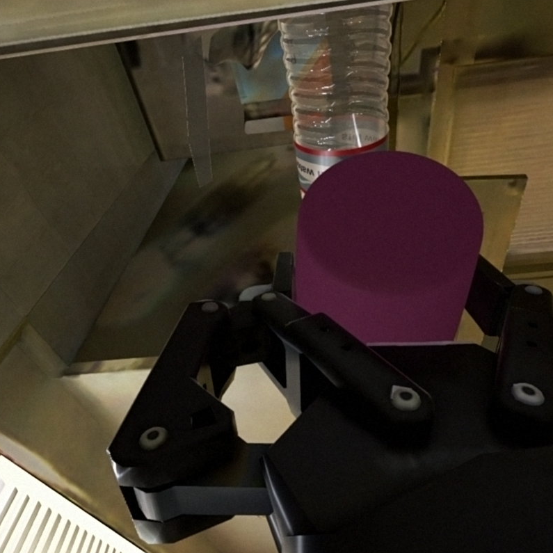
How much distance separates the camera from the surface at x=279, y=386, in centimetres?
11.7 centimetres.
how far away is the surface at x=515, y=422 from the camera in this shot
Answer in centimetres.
6.9 centimetres.
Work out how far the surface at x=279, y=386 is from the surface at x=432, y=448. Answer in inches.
2.2 inches.
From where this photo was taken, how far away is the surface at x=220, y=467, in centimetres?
7.7 centimetres.
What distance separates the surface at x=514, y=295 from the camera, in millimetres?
113 millimetres.
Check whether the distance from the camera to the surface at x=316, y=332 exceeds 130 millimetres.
No.
